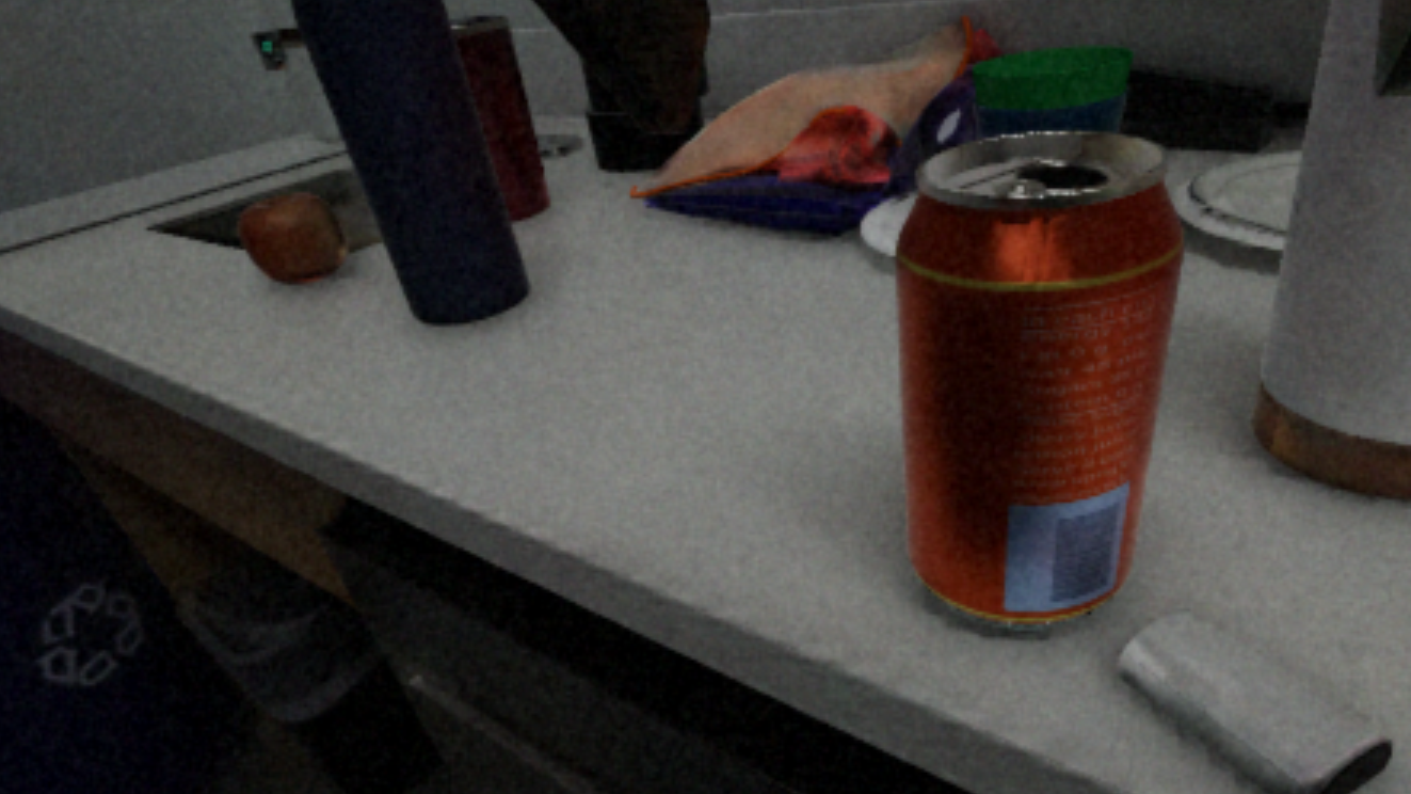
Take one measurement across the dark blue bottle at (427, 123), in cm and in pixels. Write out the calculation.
Real span ≈ 7.1 cm
Endpoints: (347, 150), (476, 107)
Span in pixels = √((476 − 347)² + (150 − 107)²) = 136 px
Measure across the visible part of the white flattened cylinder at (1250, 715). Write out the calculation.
Real span ≈ 2.6 cm
Endpoints: (1222, 758), (1281, 669)
Span in pixels = √((1281 − 1222)² + (758 − 669)²) = 107 px
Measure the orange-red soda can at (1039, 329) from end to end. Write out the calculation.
Real span ≈ 12.8 cm
Endpoints: (1039, 131), (1039, 629)
Span in pixels = 629 − 131 = 498 px
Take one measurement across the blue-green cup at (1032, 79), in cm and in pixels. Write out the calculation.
Real span ≈ 7.4 cm
Endpoints: (976, 84), (1129, 72)
Span in pixels = √((1129 − 976)² + (84 − 72)²) = 153 px
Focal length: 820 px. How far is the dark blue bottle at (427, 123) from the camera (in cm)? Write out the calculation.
Depth = focal length × real span ÷ span in pixels = 820 × 7.1 ÷ 136 = 42.8 cm
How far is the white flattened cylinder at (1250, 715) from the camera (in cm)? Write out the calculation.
Depth = focal length × real span ÷ span in pixels = 820 × 2.6 ÷ 107 = 19.9 cm
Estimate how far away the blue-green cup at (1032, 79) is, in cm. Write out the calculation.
Depth = focal length × real span ÷ span in pixels = 820 × 7.4 ÷ 153 = 39.7 cm
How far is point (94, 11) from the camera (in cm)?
141.1
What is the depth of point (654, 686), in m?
0.32
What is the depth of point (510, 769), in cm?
45.8
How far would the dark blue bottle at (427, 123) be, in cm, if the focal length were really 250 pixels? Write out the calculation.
Depth = focal length × real span ÷ span in pixels = 250 × 7.1 ÷ 136 = 13.1 cm
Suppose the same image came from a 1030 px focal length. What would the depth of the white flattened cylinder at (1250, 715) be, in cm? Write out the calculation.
Depth = focal length × real span ÷ span in pixels = 1030 × 2.6 ÷ 107 = 25.0 cm
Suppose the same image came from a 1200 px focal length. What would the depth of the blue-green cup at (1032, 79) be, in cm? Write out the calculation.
Depth = focal length × real span ÷ span in pixels = 1200 × 7.4 ÷ 153 = 58.0 cm
